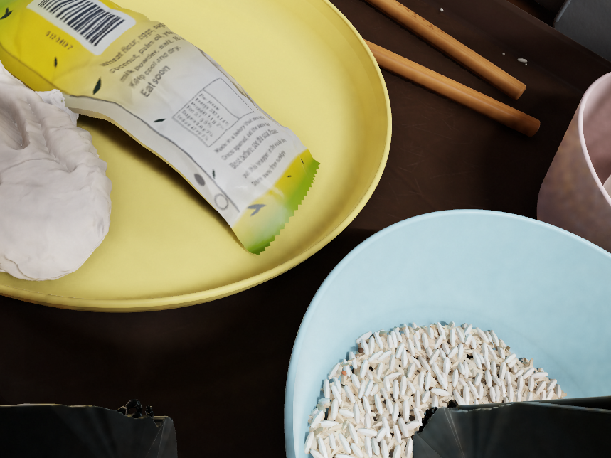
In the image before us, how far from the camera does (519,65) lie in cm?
28.5

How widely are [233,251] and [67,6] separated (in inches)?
4.15

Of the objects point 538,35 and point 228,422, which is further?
point 538,35

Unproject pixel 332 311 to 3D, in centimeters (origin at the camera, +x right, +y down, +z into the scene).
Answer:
(0.7, 2.1, 14.0)

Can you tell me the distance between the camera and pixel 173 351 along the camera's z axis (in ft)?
0.522

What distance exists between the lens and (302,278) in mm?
183

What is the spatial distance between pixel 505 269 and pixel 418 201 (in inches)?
2.24

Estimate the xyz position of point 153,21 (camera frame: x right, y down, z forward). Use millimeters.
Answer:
(-55, -75, 199)

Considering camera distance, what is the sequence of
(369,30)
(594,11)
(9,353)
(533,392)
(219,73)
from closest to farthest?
(9,353) → (533,392) → (219,73) → (369,30) → (594,11)

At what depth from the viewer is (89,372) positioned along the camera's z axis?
0.151 metres

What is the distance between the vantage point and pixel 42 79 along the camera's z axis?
19.0 cm

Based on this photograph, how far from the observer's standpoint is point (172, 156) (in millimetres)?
176

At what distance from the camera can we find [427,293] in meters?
0.171

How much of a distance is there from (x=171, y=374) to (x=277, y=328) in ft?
0.115

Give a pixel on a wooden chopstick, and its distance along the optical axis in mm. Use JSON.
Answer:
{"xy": [407, 20], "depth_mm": 275}

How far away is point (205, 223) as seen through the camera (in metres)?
0.183

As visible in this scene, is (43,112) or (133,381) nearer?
(133,381)

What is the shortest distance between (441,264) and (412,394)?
4.0cm
